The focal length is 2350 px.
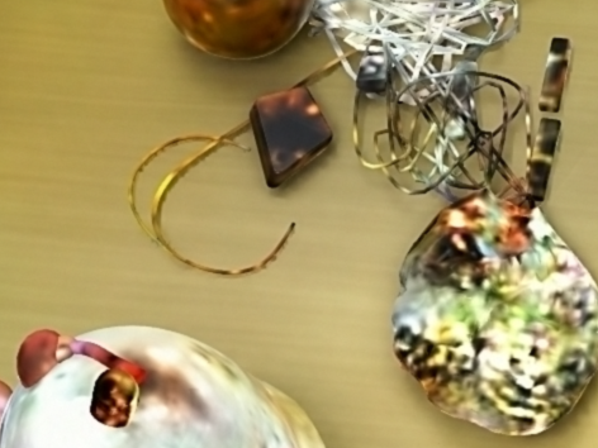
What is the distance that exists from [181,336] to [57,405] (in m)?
0.10

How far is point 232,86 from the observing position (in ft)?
5.28

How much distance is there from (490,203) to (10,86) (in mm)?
355

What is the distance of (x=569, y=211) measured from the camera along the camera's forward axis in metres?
1.52

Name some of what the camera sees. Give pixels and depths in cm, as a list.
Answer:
- wrapper [502, 336]: 144.2 cm
- dark brown diamond block [294, 120]: 157.0 cm

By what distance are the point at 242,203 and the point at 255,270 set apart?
53 mm

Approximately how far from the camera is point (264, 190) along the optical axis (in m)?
1.56

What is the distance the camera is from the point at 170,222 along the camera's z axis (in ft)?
5.11

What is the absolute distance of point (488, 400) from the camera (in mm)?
1418

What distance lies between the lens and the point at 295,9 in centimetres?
158.8

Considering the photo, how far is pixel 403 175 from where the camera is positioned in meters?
1.55

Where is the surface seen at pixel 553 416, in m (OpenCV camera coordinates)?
(0.154, 0.117, 1.416)

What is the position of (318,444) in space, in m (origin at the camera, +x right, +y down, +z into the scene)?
(0.012, 0.131, 1.388)

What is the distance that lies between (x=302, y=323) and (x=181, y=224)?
0.374 ft

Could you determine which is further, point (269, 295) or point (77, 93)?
point (77, 93)

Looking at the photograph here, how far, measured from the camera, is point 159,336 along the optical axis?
1.30m
